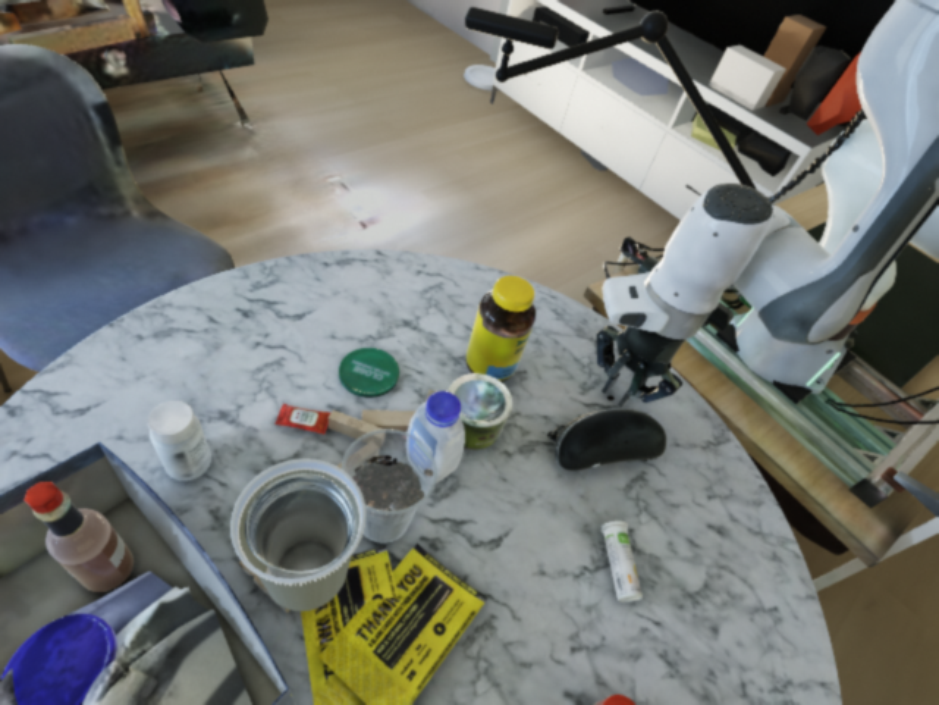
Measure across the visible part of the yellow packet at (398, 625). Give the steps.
True span ≈ 9.9 cm
Edges: (370, 600), (441, 662)
Span in the image = √((441 - 370)² + (662 - 600)²) = 94 px
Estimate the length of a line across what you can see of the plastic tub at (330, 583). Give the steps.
True span ≈ 13.3 cm
Edges: (269, 594), (321, 461)
Span in the image = √((321 - 269)² + (594 - 461)²) = 143 px
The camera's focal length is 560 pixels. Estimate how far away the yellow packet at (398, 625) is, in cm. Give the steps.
Depth = focal length · true span / span in the image = 560 · 9.9 / 94 = 59.0 cm
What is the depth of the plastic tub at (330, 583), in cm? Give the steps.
Depth = focal length · true span / span in the image = 560 · 13.3 / 143 = 52.1 cm
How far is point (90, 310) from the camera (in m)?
1.159
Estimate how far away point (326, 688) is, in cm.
54.8
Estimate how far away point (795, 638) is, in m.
0.665
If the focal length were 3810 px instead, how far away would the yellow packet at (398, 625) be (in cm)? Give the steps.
Depth = focal length · true span / span in the image = 3810 · 9.9 / 94 = 401.3 cm
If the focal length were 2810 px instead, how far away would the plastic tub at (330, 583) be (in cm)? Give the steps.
Depth = focal length · true span / span in the image = 2810 · 13.3 / 143 = 261.3 cm
